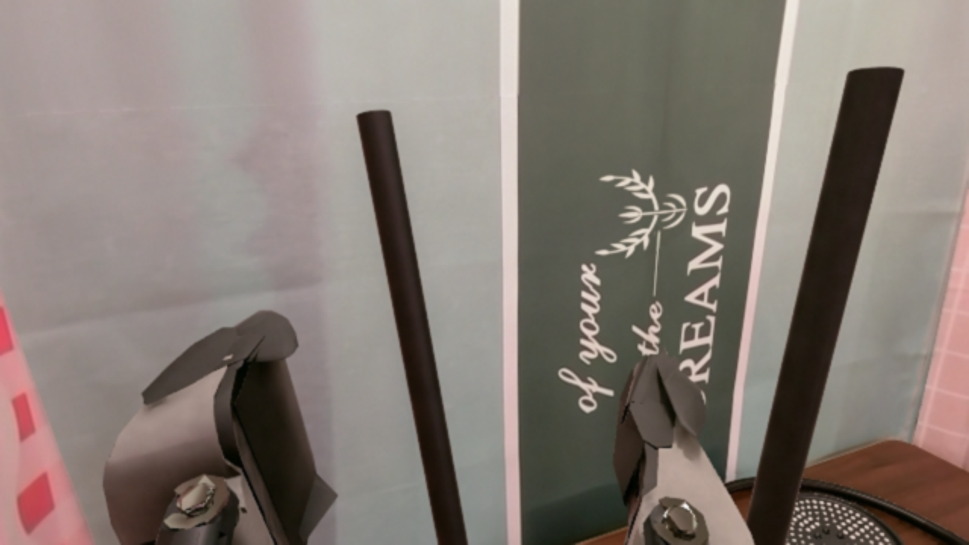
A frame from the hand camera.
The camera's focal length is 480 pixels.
How far to the side of the end effector does the stool located at [812, 351] lie? Reply in plain English.
To be in line with the stool located at [812, 351], the fingertips should slide 17.8 cm to the right.
If the end effector travels 20 cm straight along where it's pointed, does it stop short of the stool located at [812, 351]? Yes or no?
no
In 3D, how far are the fingertips from the point at [379, 220]? Reply in plain English.
Distance from the fingertips to the point at [379, 220]: 19.4 cm.
Tell me the sideways offset of the point at [825, 358] relative to the end effector. Reply in plain English.
The arm's lateral step to align the jaws with the point at [825, 358] is 18.5 cm to the right.
Ignoring left-right and up-down, how far ahead of the fingers along the gripper's axis is the point at [398, 226]? Reply in plain English.
For the fingertips to be even with the point at [398, 226], the arm must advance 17.5 cm.
Relative to my fingertips, how far to the side is the point at [398, 226]? Reply in plain English.
Compared with the fingertips, the point at [398, 226] sits off to the side by 5.0 cm to the left.
